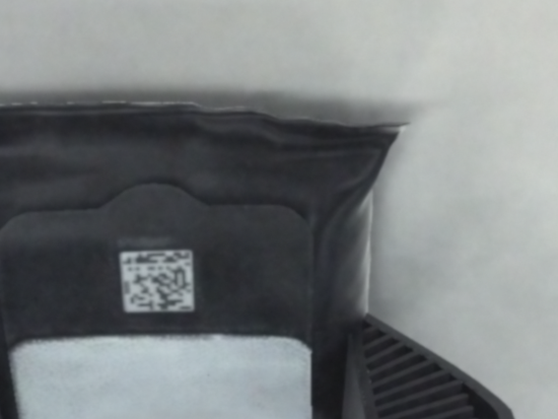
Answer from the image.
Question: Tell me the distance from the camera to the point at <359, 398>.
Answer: I'd estimate 16.6 centimeters.

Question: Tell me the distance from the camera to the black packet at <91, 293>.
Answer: I'd estimate 16.6 centimeters.

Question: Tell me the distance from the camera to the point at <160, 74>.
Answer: I'd estimate 17.1 centimeters.

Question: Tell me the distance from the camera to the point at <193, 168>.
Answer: I'd estimate 16.2 centimeters.

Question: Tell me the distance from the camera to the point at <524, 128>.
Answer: I'd estimate 17.9 centimeters.

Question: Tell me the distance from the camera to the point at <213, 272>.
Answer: I'd estimate 16.6 centimeters.

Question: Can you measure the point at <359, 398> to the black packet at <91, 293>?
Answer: Roughly 5.0 centimeters.

